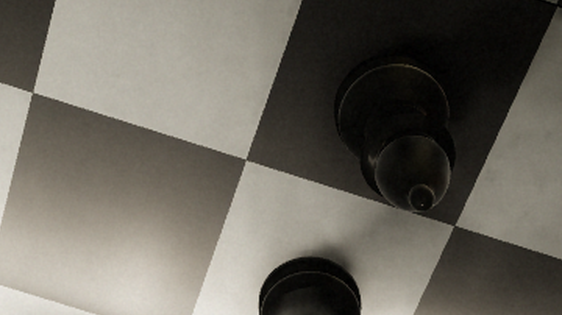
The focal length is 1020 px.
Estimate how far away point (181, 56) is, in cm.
12.1
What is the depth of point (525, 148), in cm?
12.2
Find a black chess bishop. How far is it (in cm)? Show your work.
Position in the image: (412, 109)
Edges: (354, 156), (447, 109)
Size in the image = sqrt((447 - 354)**2 + (156 - 109)**2) = 104 px
Real size ~ 1.2 cm
Depth = focal length * real size / size in the image = 1020 * 1.2 / 104 = 11.8 cm
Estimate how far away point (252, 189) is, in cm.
12.8
